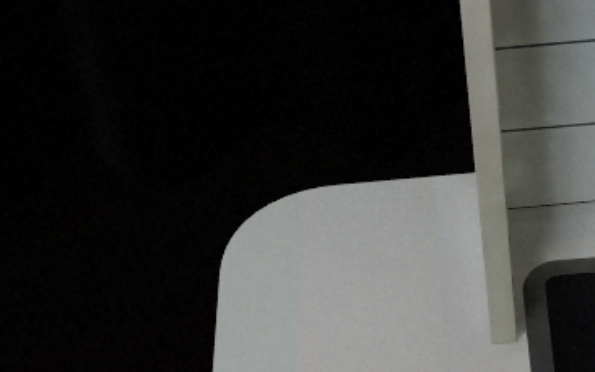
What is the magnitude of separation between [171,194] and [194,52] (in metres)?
0.129

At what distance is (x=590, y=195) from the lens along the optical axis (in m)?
0.708

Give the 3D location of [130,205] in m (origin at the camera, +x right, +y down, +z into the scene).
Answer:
(-0.140, 0.016, 1.608)

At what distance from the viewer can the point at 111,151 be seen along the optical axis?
1.630 m

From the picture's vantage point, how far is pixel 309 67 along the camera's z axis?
5.241ft

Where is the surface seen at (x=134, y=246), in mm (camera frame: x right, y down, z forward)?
(-134, 49, 1568)

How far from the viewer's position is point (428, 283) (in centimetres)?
68.7

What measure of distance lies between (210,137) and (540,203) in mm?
924

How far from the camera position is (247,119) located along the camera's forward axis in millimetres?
1648

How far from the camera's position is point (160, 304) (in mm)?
1509

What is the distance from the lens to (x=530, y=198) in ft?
2.327

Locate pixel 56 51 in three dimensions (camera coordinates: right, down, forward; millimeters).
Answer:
(-202, -113, 1600)

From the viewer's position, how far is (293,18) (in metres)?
1.574

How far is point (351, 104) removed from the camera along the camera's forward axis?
157.9cm
